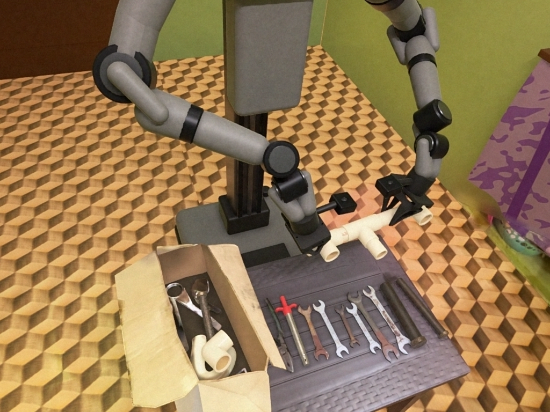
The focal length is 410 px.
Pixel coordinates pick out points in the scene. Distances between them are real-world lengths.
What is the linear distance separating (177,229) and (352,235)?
0.86m

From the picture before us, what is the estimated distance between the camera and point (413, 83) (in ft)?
3.06

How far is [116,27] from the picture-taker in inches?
24.13

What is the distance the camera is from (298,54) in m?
0.90

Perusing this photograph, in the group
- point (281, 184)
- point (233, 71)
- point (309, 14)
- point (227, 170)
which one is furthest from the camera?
point (227, 170)

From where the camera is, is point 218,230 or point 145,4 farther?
point 218,230

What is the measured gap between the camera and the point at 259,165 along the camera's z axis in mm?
1266

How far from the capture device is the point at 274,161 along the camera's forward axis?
2.263 ft

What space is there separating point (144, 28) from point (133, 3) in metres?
0.04

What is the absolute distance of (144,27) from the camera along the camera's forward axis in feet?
2.01

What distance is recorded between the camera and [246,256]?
4.583 feet

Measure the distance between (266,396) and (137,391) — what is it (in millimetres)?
213

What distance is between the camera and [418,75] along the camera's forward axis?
0.93 m

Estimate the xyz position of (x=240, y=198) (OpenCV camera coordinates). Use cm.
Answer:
(-11.2, -2.4, 134.3)

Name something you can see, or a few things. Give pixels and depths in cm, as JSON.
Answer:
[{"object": "cream pipe assembly", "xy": [361, 226], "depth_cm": 92.1}, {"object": "cream elbow fitting", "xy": [211, 347], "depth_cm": 78.9}, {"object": "medium rusty brown spanner", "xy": [317, 341], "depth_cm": 96.3}, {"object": "thick dark metal pin", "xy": [406, 325], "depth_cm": 98.3}, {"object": "large rusty silver spanner", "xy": [386, 317], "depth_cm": 102.1}, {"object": "medium silver spanner", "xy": [332, 333], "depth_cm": 98.0}]

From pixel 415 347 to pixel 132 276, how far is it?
26.08 inches

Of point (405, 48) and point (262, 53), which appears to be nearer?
point (262, 53)

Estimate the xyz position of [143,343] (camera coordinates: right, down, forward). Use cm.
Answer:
(-23.2, 24.4, 72.4)
